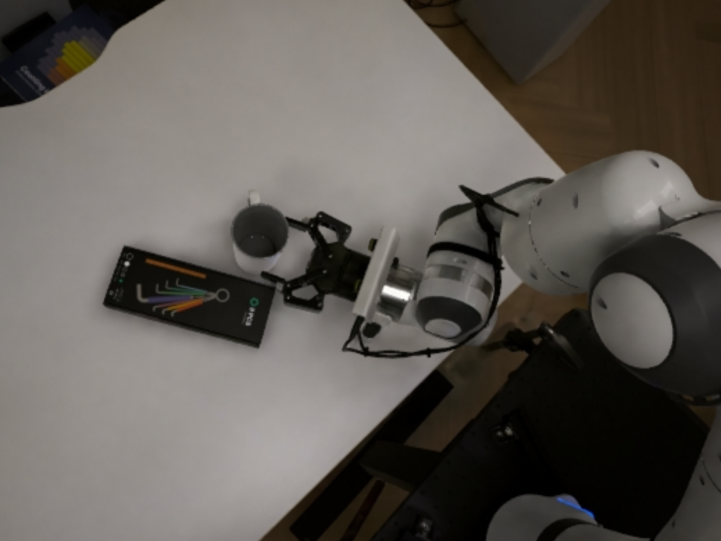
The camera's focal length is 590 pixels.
The white mug at pixel (257, 223): less than 0.41m from camera? (Y/N)
N.

How far off is the black hex key box at pixel (242, 313) from whoever took this picture?
Roughly 0.909m.

which of pixel (378, 107) and pixel (552, 493) does the camera see from farther away
Pixel (378, 107).

Say which is nearer to the lens: pixel (204, 405) or pixel (31, 77).
Pixel (204, 405).

What's the z-distance of pixel (161, 166) from the camera?
Roughly 0.969m.

How far off is the black hex key box at pixel (242, 313) from the white mug at pixel (257, 223)?
Roughly 0.144m.

Tell me how far into the scene pixel (266, 92) sits, measured from the camera.
Roughly 1.040m.

Find the distance between pixel (493, 373) and the camera.
Roughly 1.780m.

